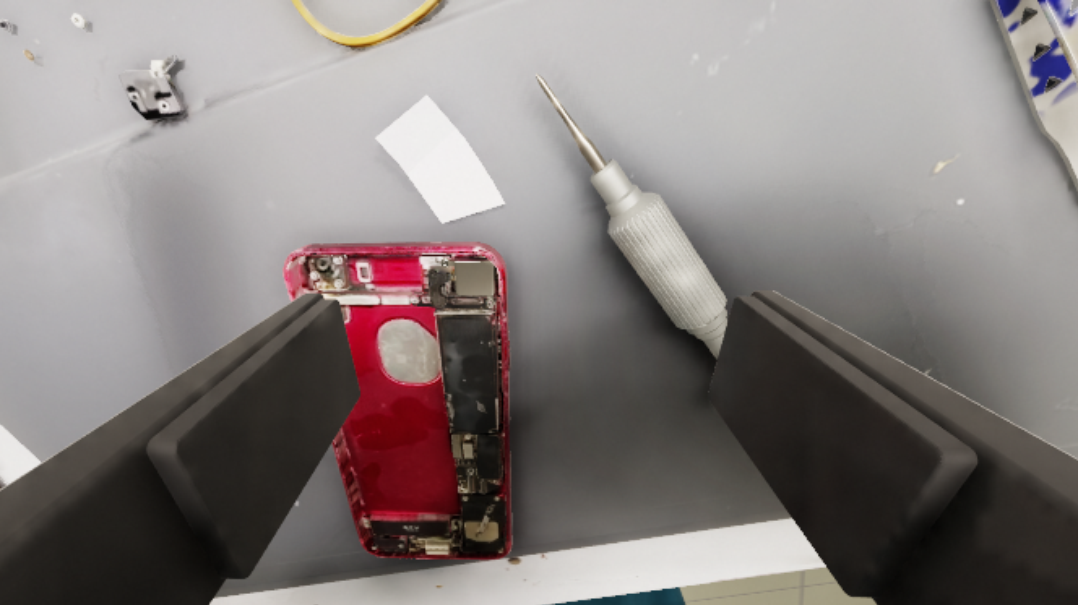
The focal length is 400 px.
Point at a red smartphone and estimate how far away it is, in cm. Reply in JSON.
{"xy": [408, 492], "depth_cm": 16.5}
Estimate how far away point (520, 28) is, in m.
0.093
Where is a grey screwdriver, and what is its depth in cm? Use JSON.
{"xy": [651, 244], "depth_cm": 10.0}
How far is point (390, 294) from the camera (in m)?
0.121
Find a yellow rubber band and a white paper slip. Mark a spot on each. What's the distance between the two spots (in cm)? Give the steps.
Yellow rubber band: at (301, 5), depth ≈ 9.2 cm
White paper slip: at (457, 174), depth ≈ 10.6 cm
Difference across the image ≈ 4.7 cm
Depth difference = 10.6 − 9.2 = 1.4 cm
Total distance = √(difference across the image² + depth difference²) = √(4.7² + 1.4²) = 4.9 cm
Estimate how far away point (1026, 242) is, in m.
0.111
